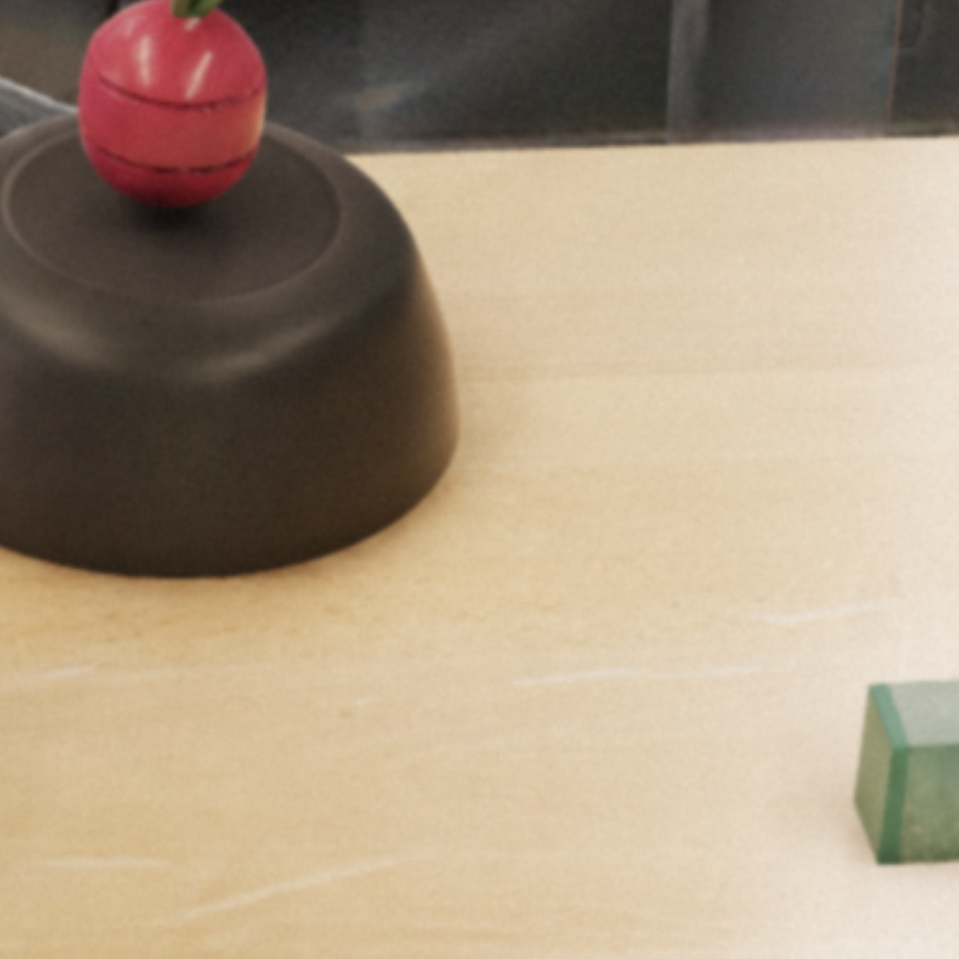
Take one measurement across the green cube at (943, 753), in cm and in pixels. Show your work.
Actual size ~ 4.6 cm
Edges: (943, 681), (943, 861)
Size in pixels = 861 - 681 = 180 px
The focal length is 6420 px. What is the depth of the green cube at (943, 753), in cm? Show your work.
Depth = focal length * actual size / size in pixels = 6420 * 4.6 / 180 = 164.1 cm
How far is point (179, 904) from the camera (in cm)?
162.2
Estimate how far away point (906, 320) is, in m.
1.866
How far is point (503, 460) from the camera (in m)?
1.796
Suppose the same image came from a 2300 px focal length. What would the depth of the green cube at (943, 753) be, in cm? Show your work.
Depth = focal length * actual size / size in pixels = 2300 * 4.6 / 180 = 58.8 cm
